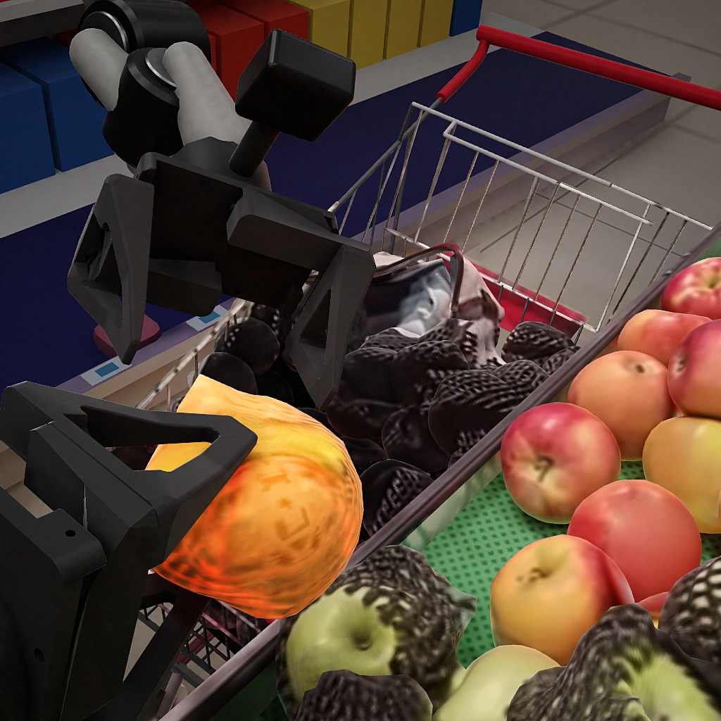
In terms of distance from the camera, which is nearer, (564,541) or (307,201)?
(564,541)

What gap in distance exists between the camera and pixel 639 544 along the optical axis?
19.54 inches

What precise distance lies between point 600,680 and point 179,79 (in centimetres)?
35.4

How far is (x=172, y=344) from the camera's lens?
1.81m

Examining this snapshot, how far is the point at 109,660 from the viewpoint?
0.25 meters

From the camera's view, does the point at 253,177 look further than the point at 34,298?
No

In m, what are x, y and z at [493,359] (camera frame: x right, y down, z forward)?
(0.150, -0.001, 1.022)

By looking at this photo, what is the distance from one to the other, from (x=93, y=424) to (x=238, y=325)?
2.672 feet

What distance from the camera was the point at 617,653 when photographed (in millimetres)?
335

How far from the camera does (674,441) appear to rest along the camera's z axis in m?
0.55

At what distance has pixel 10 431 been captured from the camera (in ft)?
0.85

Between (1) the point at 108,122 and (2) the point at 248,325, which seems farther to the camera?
(2) the point at 248,325

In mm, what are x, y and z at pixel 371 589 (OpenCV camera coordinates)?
(5, 113, 445)

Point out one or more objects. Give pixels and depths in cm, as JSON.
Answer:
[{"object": "red apple", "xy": [542, 458], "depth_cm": 55.7}, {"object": "shopping cart", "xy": [535, 306], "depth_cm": 121.3}]

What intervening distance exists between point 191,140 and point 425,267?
646 mm

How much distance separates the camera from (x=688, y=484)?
0.54 metres

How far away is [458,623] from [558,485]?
0.13 metres

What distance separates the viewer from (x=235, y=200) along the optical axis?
0.43 m
